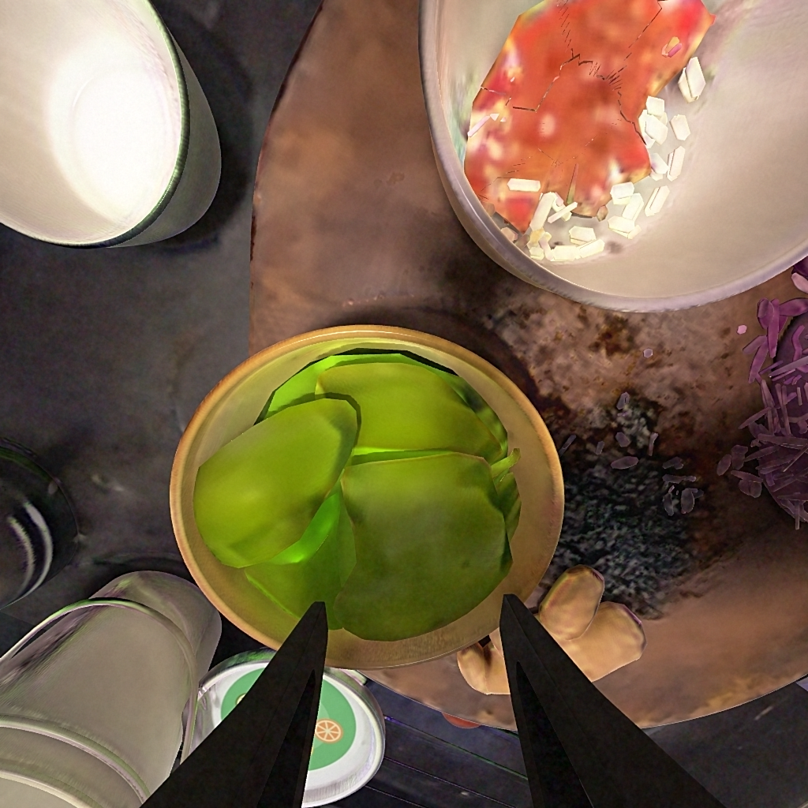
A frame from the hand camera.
Measured from the fingertips in the gripper frame, the lettuce leaf at pixel (431, 562) lies 6 mm right, 6 mm up and 12 mm forward.
In the comparison of point (608, 370) and point (416, 139), the gripper's nearest is point (608, 370).
The fingertips will meet the chopped red food at pixel (576, 104) after a gripper-frame move of 50 mm right, 137 mm up and 64 mm forward.
The lateral and vertical move bringing the gripper in line with point (30, 698) is 189 mm left and 110 mm down.
Looking down the gripper's axis, the fingertips are behind point (30, 698) by 37 mm.
